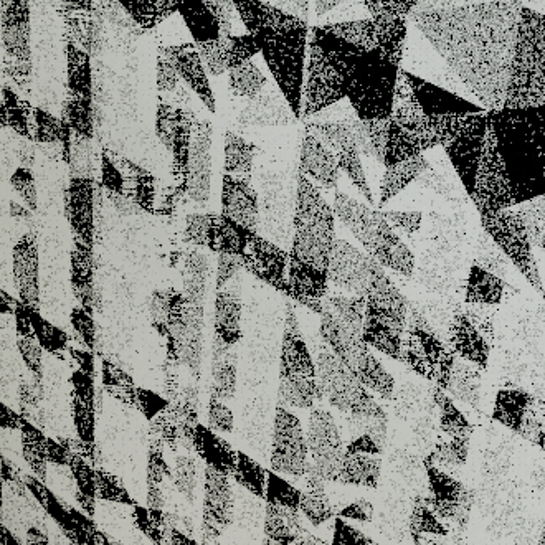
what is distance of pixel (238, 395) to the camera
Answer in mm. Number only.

741

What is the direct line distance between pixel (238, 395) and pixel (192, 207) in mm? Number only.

99

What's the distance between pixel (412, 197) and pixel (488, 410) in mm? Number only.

94

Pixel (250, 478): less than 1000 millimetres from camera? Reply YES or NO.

YES.

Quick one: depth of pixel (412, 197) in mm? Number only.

606

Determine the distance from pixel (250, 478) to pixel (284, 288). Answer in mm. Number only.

117

